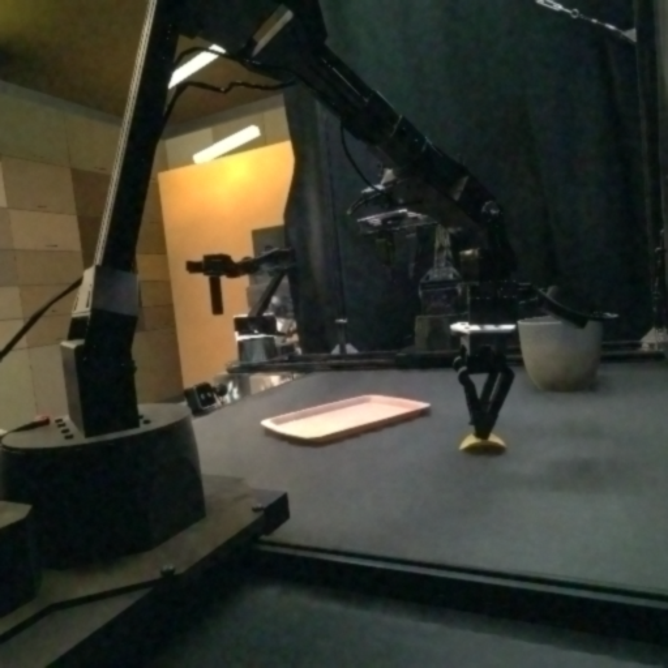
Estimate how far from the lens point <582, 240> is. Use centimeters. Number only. 120.8
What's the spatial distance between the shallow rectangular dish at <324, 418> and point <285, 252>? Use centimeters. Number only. 86.1
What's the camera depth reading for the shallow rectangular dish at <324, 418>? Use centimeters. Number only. 80.9
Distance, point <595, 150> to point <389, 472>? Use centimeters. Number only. 97.8
